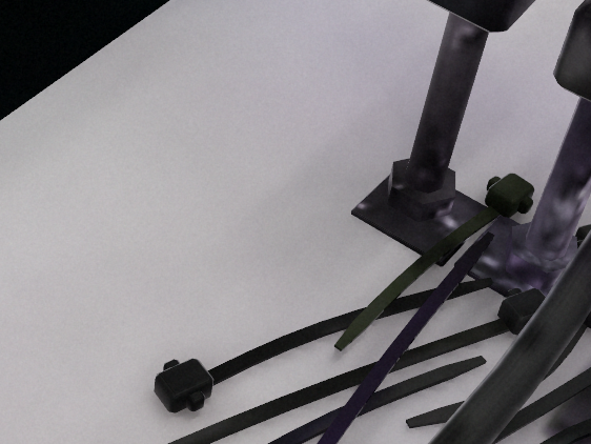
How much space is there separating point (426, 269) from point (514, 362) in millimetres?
82

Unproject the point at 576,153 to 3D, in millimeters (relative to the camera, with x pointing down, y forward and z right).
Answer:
(-13, 242, 53)

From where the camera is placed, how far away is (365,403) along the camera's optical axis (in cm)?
23.4

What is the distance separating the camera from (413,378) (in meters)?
0.242

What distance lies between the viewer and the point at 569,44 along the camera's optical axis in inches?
8.82

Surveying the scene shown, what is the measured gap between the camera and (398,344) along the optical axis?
0.243m

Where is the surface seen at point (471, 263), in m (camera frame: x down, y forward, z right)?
(0.009, 0.260, 0.036)

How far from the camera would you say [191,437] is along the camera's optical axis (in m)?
0.225

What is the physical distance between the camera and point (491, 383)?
17.8 centimetres

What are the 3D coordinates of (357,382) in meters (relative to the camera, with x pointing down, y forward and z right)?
(0.031, 0.240, 0.012)

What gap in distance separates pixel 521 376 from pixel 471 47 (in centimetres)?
8.5

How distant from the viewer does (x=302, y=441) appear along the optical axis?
22.8cm

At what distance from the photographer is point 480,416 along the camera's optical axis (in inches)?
6.84

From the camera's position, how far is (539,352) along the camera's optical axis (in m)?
0.182
